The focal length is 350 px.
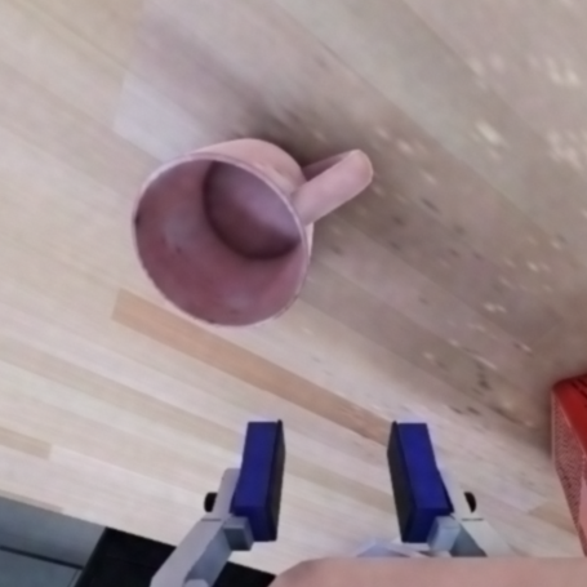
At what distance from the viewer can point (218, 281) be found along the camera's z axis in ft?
0.731

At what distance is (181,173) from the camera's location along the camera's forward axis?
0.196 m

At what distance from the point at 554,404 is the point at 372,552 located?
331mm

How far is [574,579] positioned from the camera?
4.0 cm

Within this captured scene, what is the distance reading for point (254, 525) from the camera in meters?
0.091

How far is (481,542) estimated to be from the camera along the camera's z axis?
73 mm

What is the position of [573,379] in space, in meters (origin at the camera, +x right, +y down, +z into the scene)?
(0.254, 0.082, 0.281)

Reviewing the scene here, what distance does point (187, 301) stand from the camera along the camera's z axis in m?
0.190

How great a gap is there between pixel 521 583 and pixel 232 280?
0.683ft

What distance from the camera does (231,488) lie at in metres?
0.095

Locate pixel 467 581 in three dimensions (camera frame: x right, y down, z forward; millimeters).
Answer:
(26, 43, 41)

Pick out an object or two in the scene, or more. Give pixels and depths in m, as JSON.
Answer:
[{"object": "pink cup", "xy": [238, 244], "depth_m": 0.266}]

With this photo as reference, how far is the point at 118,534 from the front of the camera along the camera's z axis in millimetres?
634

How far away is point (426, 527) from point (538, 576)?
5.2cm
